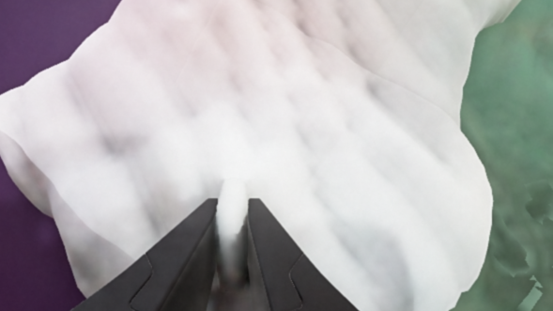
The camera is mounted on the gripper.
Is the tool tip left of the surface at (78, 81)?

no

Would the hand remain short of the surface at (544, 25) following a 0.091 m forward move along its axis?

yes

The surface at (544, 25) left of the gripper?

no

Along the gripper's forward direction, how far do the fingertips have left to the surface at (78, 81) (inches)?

3.1 in more.

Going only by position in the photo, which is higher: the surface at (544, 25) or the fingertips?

In the photo, the surface at (544, 25) appears higher than the fingertips.

